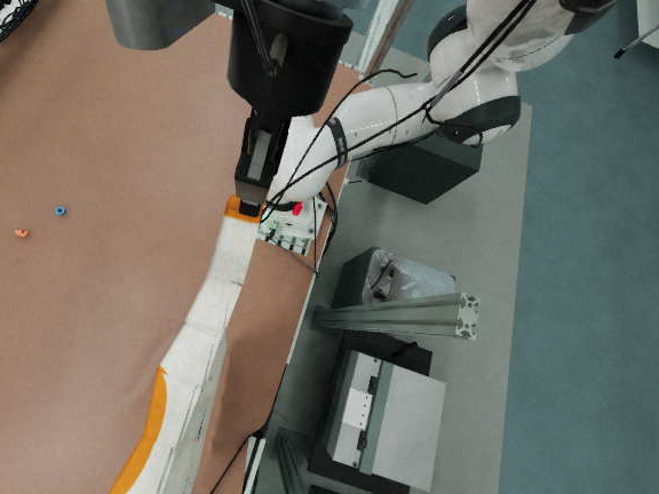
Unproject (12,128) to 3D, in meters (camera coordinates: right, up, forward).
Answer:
(-0.948, 0.354, 0.687)

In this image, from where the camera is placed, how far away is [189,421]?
347 mm

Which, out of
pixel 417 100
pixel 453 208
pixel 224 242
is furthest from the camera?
pixel 453 208

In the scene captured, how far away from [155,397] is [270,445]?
4.107 ft

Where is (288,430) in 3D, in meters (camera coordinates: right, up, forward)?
(-0.218, -0.921, 1.371)

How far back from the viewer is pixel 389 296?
1228 mm

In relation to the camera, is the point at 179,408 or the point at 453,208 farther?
the point at 453,208

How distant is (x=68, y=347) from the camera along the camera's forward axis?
60.9 cm

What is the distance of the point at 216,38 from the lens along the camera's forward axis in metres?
0.969

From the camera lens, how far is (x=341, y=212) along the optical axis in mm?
1779

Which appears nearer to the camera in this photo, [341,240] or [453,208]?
[341,240]

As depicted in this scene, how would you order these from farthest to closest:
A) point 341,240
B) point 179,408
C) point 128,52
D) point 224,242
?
point 341,240
point 128,52
point 179,408
point 224,242

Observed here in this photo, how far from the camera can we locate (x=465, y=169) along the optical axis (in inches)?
62.19

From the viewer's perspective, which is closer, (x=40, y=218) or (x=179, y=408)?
(x=179, y=408)

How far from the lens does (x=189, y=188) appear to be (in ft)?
2.631

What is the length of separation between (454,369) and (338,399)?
81.4 cm

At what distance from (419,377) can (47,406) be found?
1.291 m

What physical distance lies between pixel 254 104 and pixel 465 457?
2.029m

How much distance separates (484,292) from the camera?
1.925m

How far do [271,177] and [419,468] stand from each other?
142.6 cm

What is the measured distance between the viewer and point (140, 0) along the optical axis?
0.121 metres

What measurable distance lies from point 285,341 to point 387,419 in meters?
0.712

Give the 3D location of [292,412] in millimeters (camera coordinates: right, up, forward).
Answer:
(-205, -847, 1403)
